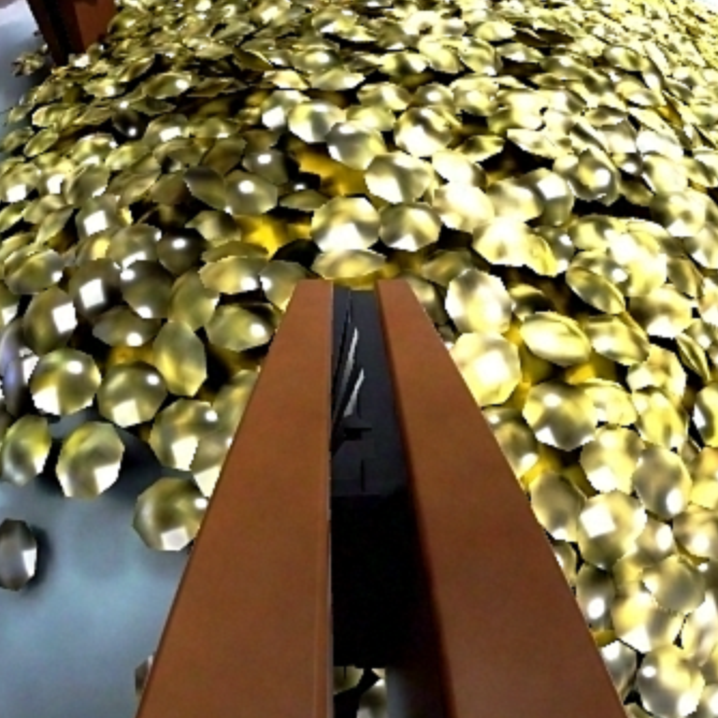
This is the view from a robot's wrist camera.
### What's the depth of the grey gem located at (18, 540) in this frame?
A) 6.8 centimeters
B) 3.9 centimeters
A

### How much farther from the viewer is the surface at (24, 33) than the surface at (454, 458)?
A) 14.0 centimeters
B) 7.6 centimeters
A

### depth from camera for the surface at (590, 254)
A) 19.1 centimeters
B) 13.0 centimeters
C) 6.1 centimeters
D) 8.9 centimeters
D

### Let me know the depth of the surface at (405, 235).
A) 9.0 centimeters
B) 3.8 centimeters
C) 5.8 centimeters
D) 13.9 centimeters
A

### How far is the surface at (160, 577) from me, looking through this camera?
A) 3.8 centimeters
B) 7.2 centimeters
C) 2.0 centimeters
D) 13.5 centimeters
B

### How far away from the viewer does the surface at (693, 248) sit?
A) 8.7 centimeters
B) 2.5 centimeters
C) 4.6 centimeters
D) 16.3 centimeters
A

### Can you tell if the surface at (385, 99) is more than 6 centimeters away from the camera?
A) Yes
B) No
A

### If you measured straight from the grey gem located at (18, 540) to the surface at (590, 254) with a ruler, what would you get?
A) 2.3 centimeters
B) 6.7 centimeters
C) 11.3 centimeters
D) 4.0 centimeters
C

